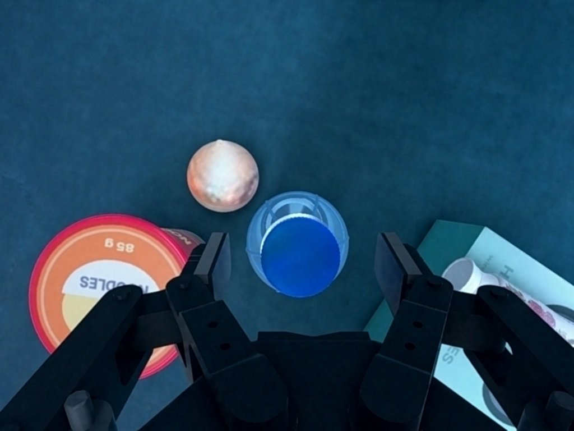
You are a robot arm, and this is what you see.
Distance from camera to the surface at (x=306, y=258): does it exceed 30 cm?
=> Nope
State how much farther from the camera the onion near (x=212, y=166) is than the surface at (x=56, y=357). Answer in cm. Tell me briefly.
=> Roughly 20.3 cm.
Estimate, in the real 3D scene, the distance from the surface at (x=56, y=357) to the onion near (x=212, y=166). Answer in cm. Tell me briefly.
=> Around 21.7 cm.
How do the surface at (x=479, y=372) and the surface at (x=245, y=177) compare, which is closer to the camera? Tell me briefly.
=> the surface at (x=479, y=372)
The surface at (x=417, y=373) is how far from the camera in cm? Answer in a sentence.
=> Its depth is about 7.6 cm.
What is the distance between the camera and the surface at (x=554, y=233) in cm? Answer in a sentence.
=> I'd estimate 35.9 cm.
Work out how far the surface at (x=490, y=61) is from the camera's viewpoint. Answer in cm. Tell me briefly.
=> Somewhere near 35.1 cm.
